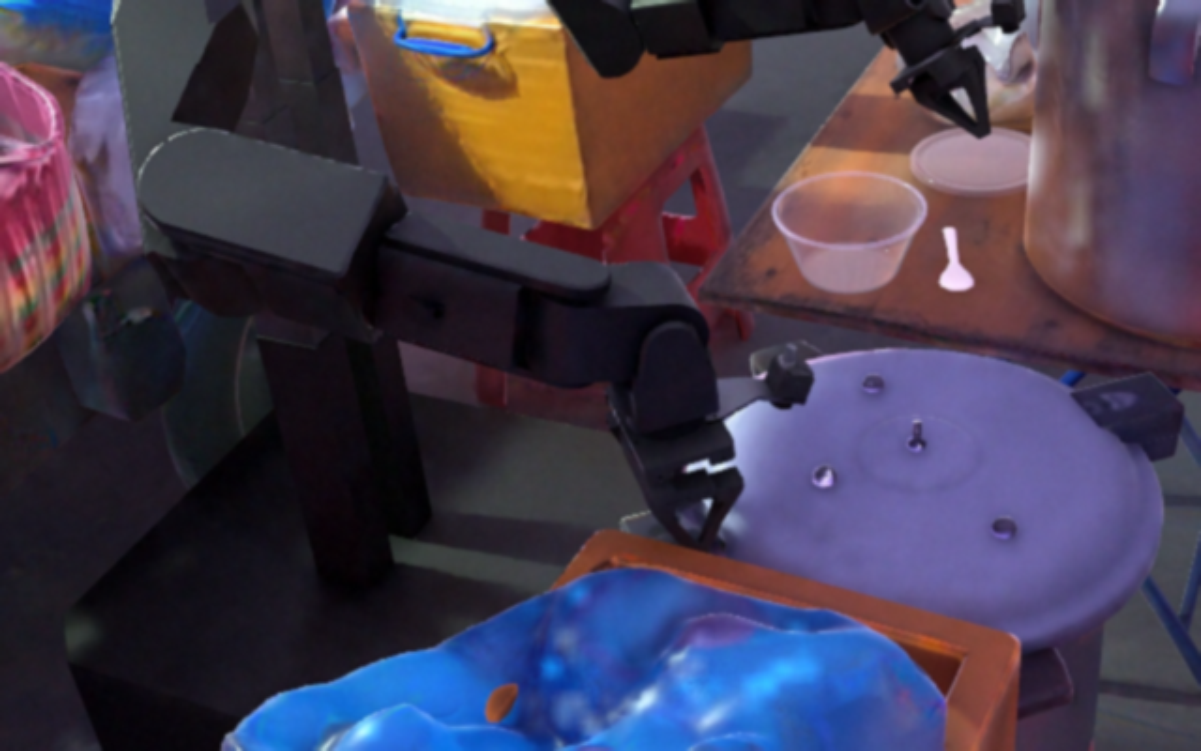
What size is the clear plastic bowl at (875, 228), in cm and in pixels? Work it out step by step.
Real span ≈ 12.1 cm
Edges: (780, 231), (917, 231)
Apparent span = 917 - 780 = 137 px
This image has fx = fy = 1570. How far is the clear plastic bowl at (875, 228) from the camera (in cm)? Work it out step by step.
Distance from the camera = focal length × real span / apparent span = 1570 × 12.1 / 137 = 138.7 cm
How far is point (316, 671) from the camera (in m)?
1.791
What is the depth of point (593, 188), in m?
2.129
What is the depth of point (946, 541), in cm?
109.1
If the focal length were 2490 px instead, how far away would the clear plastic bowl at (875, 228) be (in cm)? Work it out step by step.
Distance from the camera = focal length × real span / apparent span = 2490 × 12.1 / 137 = 219.9 cm
